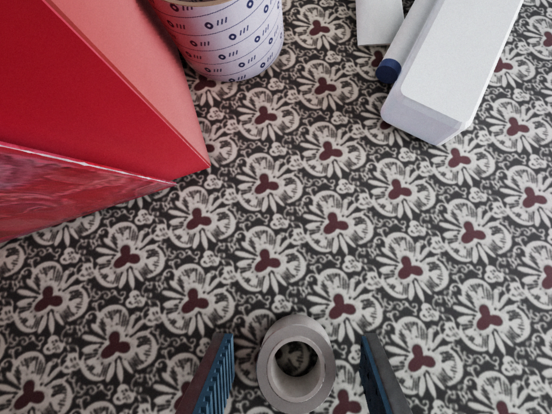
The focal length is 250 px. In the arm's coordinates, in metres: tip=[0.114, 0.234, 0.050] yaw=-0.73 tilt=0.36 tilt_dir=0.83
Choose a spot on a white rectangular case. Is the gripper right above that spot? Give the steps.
White rectangular case: at (440, 64)
Spot straight below the gripper: (296, 342)
Error right in the picture ≈ 0.084 m
Error up in the picture ≈ 0.158 m
Picture right, in the arm's axes = (cos(yaw), sin(yaw)) = (cos(-0.73), sin(-0.73)) = (0.745, -0.667)
Picture up, in the arm's axes = (-sin(yaw), cos(yaw)) = (0.667, 0.745)
Move = error right * picture right + error up * picture up = 0.084 * (0.745, -0.667) + 0.158 * (0.667, 0.745) = (0.168, 0.062) m
New position = tip + move = (0.114, 0.234) + (0.168, 0.062) = (0.282, 0.296) m
Length of the move = sqrt(0.168^2 + 0.062^2) = 0.179 m
Lined up (within 0.02 m)? 0.179 >= 0.02, so no
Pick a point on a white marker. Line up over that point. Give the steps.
White marker: at (418, 18)
Spot straight below the gripper: (296, 342)
Error right in the picture ≈ 0.081 m
Error up in the picture ≈ 0.204 m
Picture right, in the arm's axes = (cos(yaw), sin(yaw)) = (cos(-0.73), sin(-0.73)) = (0.745, -0.667)
Picture up, in the arm's axes = (-sin(yaw), cos(yaw)) = (0.667, 0.745)
Move = error right * picture right + error up * picture up = 0.081 * (0.745, -0.667) + 0.204 * (0.667, 0.745) = (0.196, 0.098) m
New position = tip + move = (0.114, 0.234) + (0.196, 0.098) = (0.310, 0.332) m
Length of the move = sqrt(0.196^2 + 0.098^2) = 0.219 m
Lined up to begin with (within 0.02 m)? 0.219 >= 0.02, so no
